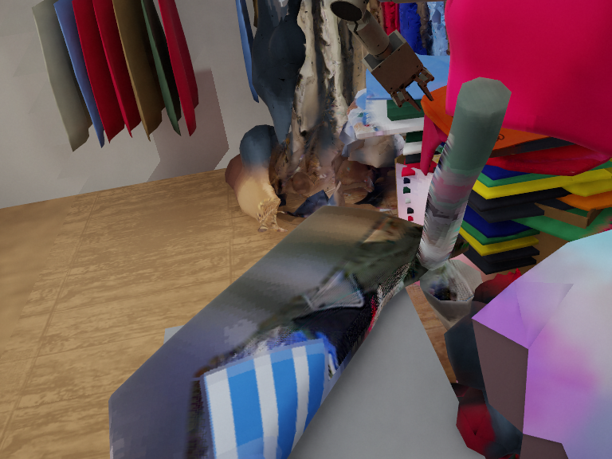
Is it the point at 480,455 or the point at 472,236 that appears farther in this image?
the point at 472,236

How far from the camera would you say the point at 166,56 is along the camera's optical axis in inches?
70.01

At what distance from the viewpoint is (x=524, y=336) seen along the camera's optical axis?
0.41 meters

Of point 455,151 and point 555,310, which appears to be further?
point 455,151

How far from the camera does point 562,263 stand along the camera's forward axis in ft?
1.35

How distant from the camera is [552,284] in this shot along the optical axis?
409 millimetres

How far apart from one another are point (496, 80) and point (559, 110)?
11.7 centimetres

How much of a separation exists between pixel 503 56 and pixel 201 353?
52.6 centimetres

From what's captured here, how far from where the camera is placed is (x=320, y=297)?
788 mm

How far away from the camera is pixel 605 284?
39.0cm

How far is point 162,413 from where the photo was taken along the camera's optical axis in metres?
0.66

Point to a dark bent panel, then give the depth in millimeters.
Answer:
(311,322), 749 millimeters

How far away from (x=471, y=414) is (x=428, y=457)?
7.1 cm

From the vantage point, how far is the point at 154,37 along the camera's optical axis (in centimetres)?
165.8

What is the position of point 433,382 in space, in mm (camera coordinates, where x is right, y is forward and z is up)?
(170, 729, -205)

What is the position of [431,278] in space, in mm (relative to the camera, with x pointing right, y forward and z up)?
(205, 890, -80)

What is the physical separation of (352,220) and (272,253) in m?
0.17

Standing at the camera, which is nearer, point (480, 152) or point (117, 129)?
point (480, 152)
